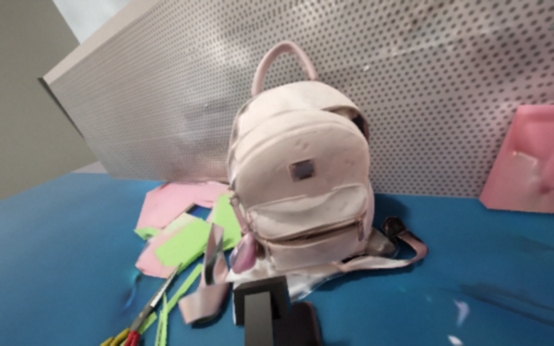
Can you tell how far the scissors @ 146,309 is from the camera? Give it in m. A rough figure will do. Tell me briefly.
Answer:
I'd estimate 0.29 meters.
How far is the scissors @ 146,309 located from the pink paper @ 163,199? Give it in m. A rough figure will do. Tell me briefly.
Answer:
Around 0.41 meters.
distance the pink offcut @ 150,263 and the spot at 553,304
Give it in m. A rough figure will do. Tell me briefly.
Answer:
0.60 meters
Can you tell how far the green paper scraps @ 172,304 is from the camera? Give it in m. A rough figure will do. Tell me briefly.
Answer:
Close to 0.30 meters.
